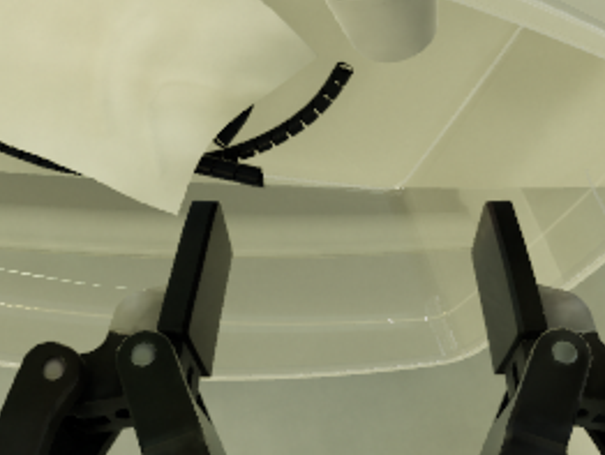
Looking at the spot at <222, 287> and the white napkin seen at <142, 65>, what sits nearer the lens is the spot at <222, 287>.
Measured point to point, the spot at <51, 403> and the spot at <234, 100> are 159mm apart.
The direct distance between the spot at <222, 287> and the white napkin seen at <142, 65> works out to 114mm.
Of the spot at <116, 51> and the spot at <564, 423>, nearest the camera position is the spot at <564, 423>.
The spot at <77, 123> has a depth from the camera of 209mm.
